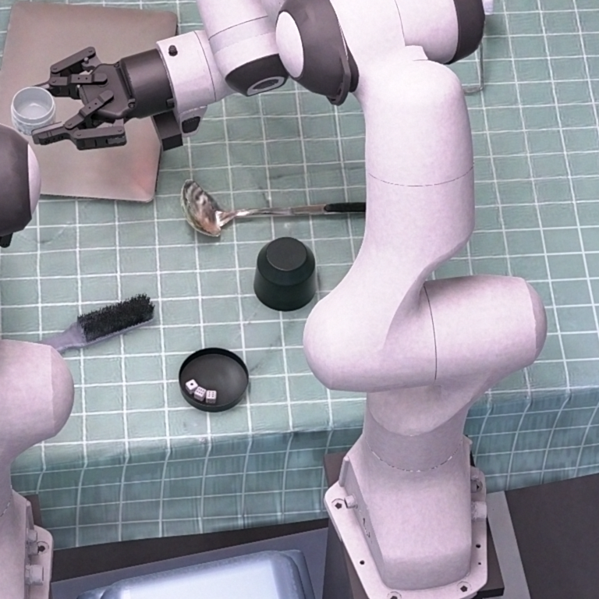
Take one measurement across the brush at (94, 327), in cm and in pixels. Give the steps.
Physical size ≈ 3.7 cm
Opposite edges: (89, 312), (100, 342)
Size in the image = √((100 - 89)² + (342 - 312)²) = 32 px
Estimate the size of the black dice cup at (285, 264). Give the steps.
Physical size ≈ 9.1 cm
Opposite edges: (285, 237), (285, 311)
Size in the image = 311 - 237 = 74 px
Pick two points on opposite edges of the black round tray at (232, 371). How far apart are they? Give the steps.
Physical size ≈ 8.2 cm
Opposite edges: (178, 379), (248, 379)
Size in the image = 248 - 178 = 70 px
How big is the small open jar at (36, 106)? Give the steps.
Physical size ≈ 5.5 cm
Opposite edges: (11, 120), (53, 98)
Size in the image = √((53 - 11)² + (120 - 98)²) = 47 px
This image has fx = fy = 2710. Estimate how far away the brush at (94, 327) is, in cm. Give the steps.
Depth = focal length × physical size / size in the image = 2710 × 3.7 / 32 = 313.3 cm
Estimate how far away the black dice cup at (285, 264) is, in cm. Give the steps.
Depth = focal length × physical size / size in the image = 2710 × 9.1 / 74 = 333.3 cm
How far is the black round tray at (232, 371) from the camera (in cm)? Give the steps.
Depth = focal length × physical size / size in the image = 2710 × 8.2 / 70 = 317.5 cm
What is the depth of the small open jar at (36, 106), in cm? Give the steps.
Depth = focal length × physical size / size in the image = 2710 × 5.5 / 47 = 317.1 cm
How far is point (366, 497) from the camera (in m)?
3.017
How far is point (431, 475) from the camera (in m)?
2.985
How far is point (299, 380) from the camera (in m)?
3.209
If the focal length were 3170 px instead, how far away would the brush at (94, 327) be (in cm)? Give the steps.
Depth = focal length × physical size / size in the image = 3170 × 3.7 / 32 = 366.5 cm
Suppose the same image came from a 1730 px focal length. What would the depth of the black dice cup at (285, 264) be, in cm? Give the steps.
Depth = focal length × physical size / size in the image = 1730 × 9.1 / 74 = 212.7 cm
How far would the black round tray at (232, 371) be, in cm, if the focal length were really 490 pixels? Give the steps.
Depth = focal length × physical size / size in the image = 490 × 8.2 / 70 = 57.4 cm
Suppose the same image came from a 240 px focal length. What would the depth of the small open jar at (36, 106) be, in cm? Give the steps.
Depth = focal length × physical size / size in the image = 240 × 5.5 / 47 = 28.1 cm
